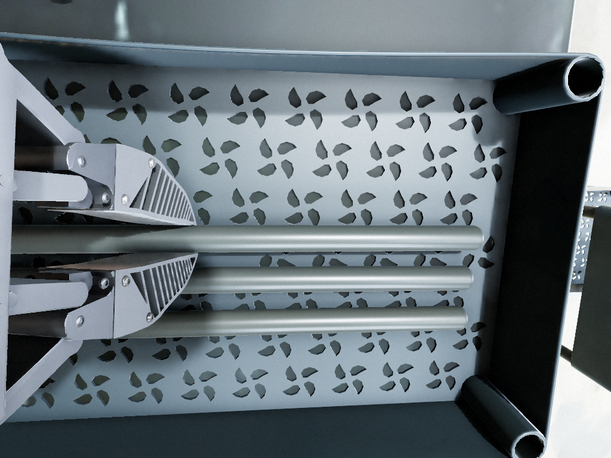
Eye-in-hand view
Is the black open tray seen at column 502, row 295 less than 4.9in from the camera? Nope
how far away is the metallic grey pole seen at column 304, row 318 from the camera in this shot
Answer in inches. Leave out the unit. 7.7
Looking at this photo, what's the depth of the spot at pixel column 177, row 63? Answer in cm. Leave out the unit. 16.9
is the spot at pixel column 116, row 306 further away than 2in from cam Yep
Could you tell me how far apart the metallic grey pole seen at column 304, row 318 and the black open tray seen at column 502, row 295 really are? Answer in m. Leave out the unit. 0.115
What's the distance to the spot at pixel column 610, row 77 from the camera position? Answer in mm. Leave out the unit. 1001
